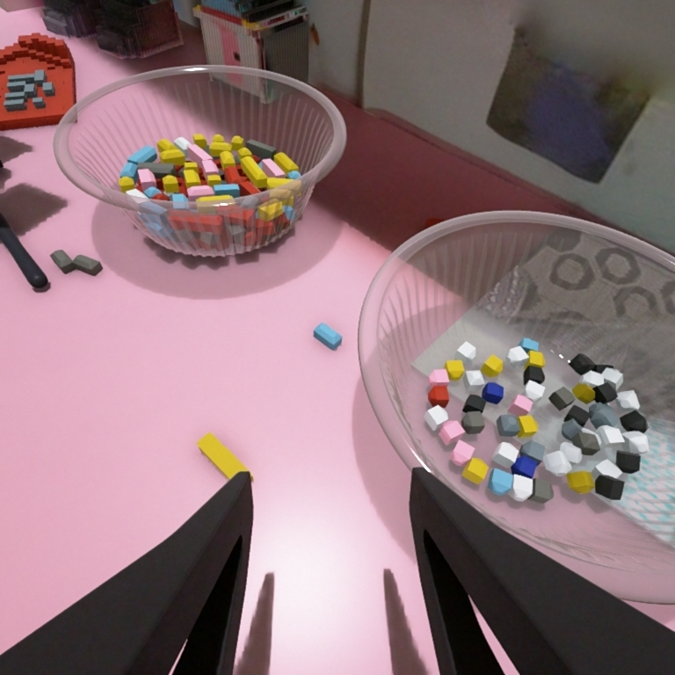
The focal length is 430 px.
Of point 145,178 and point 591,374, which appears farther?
point 145,178

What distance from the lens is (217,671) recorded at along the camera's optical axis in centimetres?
7.9

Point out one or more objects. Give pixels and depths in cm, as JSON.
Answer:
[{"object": "small yellow block", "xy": [222, 459], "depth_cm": 18.5}, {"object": "small blue block", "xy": [324, 330], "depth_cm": 22.8}]

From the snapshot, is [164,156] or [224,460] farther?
[164,156]

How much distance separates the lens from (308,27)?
389 mm

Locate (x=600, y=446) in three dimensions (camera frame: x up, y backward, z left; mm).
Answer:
(-49, -189, -117)

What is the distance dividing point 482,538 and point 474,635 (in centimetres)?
3.0

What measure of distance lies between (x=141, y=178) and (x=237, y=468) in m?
0.188

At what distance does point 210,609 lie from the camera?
0.283ft

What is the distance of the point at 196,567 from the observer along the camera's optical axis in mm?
64

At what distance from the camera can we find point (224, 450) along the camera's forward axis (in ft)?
0.614

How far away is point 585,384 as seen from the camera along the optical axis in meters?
0.206

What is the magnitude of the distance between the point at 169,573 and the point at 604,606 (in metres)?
0.057

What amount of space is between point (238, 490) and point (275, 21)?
403mm

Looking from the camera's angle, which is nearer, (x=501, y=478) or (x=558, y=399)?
(x=501, y=478)

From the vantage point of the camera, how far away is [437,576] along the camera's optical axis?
9.1cm

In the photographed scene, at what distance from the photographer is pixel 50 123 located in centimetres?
35.0

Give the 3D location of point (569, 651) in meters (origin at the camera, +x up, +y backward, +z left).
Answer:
(-0.033, -0.045, -0.025)
